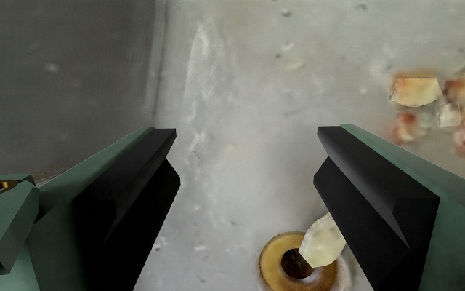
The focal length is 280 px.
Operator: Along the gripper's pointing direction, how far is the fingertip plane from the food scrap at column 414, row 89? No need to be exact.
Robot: ~0.07 m
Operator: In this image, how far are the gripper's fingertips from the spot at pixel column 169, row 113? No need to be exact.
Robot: ~0.11 m
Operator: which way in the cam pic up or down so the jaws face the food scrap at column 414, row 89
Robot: Up
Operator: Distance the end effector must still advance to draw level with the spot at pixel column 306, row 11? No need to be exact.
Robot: ~0.09 m
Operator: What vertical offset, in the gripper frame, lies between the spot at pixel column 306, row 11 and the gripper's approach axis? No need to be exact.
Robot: Up: 0.06 m
